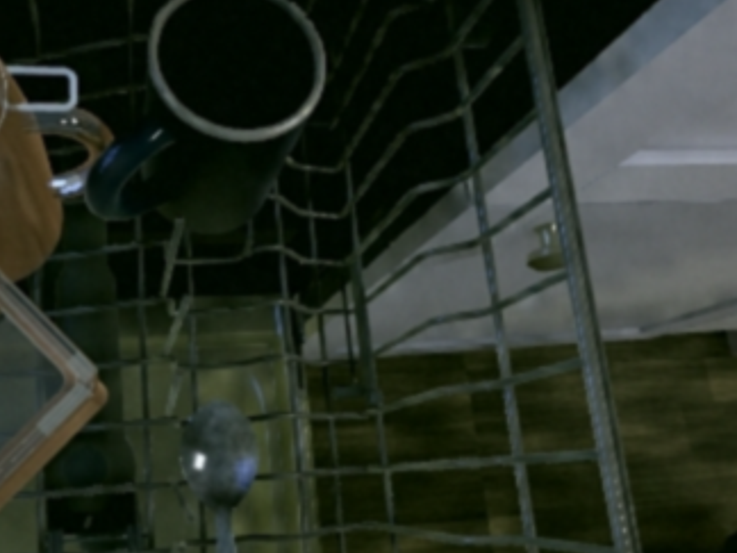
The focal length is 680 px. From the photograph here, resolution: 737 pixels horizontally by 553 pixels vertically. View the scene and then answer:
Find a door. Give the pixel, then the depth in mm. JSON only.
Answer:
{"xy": [708, 242], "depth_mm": 630}

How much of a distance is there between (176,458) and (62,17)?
560 mm

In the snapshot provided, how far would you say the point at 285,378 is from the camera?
70.8 cm

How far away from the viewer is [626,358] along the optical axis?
121.3 centimetres

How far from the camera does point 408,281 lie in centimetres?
58.0

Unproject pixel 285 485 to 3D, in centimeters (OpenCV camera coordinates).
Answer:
(-8.8, 21.8, 68.8)

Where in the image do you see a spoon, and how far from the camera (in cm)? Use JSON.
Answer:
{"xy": [219, 479], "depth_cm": 34.8}

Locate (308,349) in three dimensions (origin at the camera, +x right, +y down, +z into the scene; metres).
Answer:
(-0.079, 0.092, 0.841)

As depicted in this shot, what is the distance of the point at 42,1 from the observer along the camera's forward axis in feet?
2.648

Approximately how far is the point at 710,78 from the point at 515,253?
10.39 inches

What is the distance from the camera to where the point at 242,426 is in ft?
1.143

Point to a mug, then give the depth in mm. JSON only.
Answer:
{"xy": [258, 94], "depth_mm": 274}

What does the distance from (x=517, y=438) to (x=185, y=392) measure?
485 millimetres

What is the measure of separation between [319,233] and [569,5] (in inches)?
15.62

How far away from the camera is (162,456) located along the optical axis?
68.2 centimetres

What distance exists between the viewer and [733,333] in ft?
4.194

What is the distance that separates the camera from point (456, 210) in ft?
1.459
